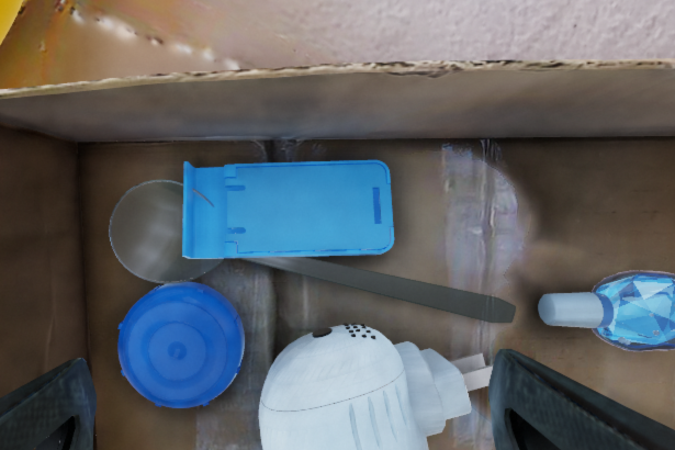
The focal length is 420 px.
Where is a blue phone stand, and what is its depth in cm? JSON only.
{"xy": [302, 192], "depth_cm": 16.1}
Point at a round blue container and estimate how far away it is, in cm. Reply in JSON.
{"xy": [158, 351], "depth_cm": 16.2}
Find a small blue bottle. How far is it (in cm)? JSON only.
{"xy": [660, 319], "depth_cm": 15.4}
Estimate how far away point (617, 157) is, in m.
0.166
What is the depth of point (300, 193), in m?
0.161
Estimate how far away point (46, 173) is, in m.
0.150
